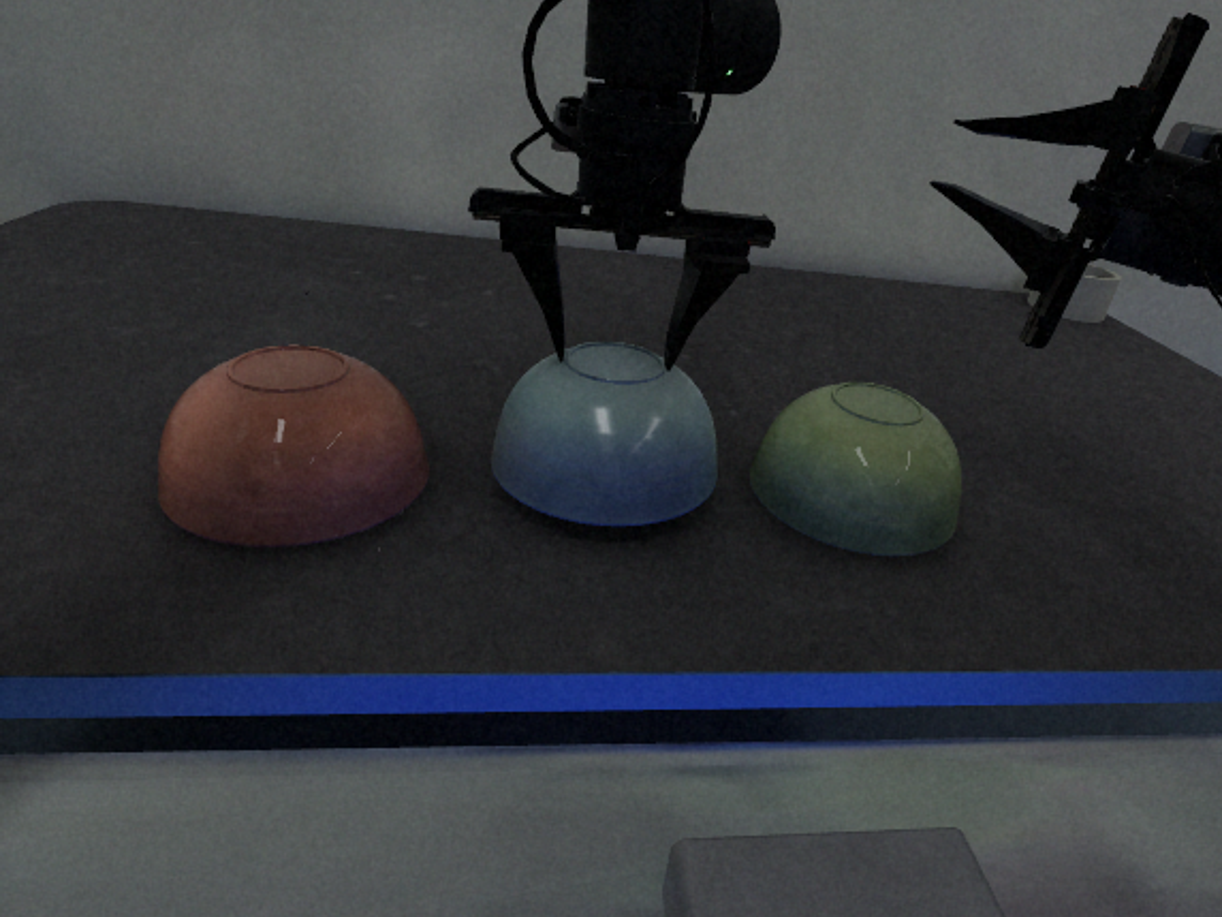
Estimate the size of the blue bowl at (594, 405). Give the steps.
Actual size ≈ 13.3 cm
Opposite edges: (495, 433), (715, 433)
Size in pixels = 715 − 495 = 220 px
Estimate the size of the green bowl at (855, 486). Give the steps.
Actual size ≈ 13.3 cm
Opposite edges: (773, 423), (956, 515)
Size in pixels = √((956 − 773)² + (515 − 423)²) = 205 px
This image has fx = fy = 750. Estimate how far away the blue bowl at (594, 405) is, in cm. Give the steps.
Depth = focal length × actual size ÷ size in pixels = 750 × 13.3 ÷ 220 = 45.3 cm
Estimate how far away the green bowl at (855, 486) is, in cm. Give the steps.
Depth = focal length × actual size ÷ size in pixels = 750 × 13.3 ÷ 205 = 48.7 cm
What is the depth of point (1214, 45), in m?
1.00
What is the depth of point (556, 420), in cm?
42.4
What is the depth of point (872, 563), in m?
0.46
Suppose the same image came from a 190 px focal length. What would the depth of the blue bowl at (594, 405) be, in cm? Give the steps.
Depth = focal length × actual size ÷ size in pixels = 190 × 13.3 ÷ 220 = 11.5 cm
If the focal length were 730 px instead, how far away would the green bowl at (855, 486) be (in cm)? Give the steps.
Depth = focal length × actual size ÷ size in pixels = 730 × 13.3 ÷ 205 = 47.4 cm
